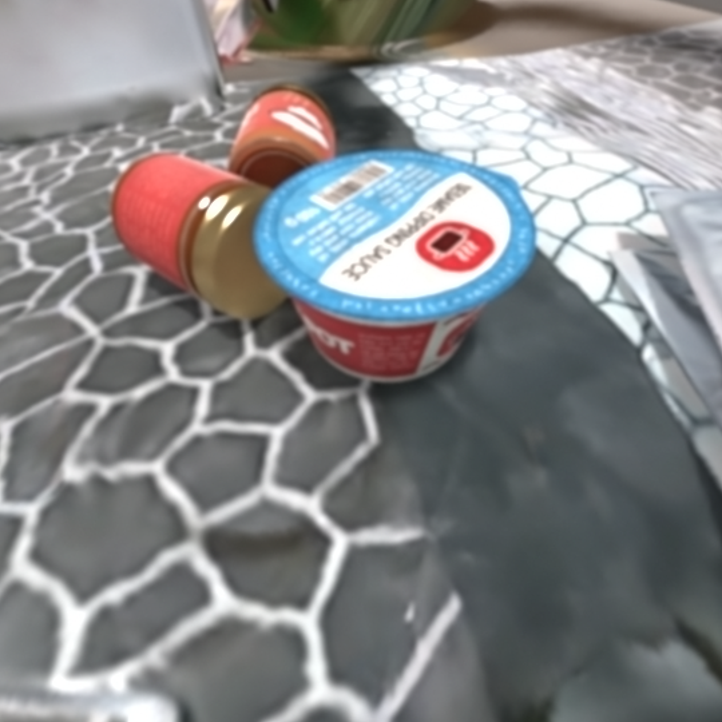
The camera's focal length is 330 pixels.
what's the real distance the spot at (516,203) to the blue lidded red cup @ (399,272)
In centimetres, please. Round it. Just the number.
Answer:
5
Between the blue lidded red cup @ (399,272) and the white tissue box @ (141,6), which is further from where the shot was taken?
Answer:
white tissue box
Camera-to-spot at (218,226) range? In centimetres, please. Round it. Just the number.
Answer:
10
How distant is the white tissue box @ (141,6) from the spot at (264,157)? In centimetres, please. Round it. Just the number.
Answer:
18
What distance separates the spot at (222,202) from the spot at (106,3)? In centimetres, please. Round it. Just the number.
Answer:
22
